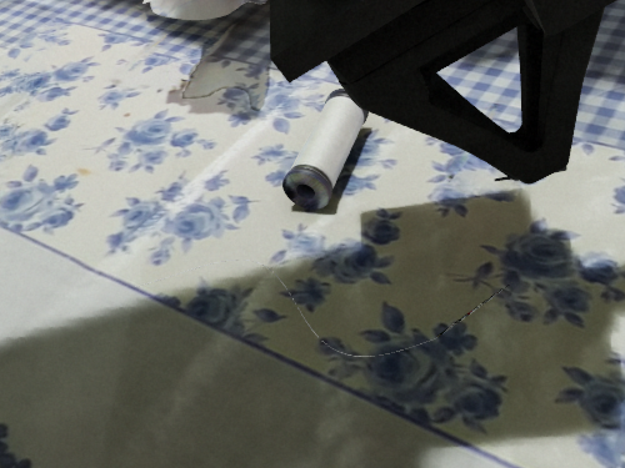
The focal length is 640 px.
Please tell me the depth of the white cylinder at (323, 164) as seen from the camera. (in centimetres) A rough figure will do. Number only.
26

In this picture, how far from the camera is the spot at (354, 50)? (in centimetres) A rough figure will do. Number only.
15

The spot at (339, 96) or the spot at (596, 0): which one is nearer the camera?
spot at (596, 0)

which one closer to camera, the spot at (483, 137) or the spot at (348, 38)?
spot at (348, 38)

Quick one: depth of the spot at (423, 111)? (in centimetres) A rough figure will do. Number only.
16

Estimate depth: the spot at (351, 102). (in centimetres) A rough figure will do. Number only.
29

